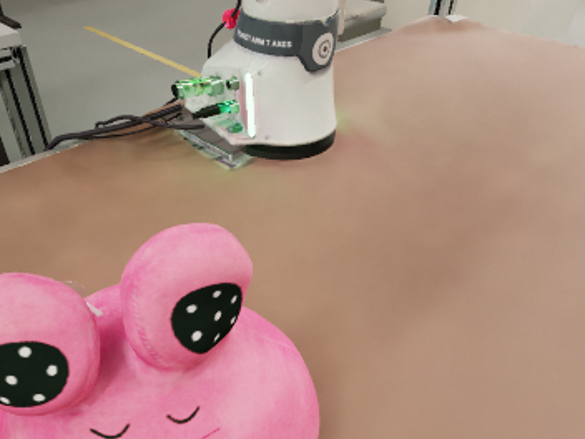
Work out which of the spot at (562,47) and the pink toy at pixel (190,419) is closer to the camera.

The pink toy at pixel (190,419).

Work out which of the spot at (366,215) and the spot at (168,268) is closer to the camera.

The spot at (168,268).

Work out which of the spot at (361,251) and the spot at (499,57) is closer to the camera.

The spot at (361,251).

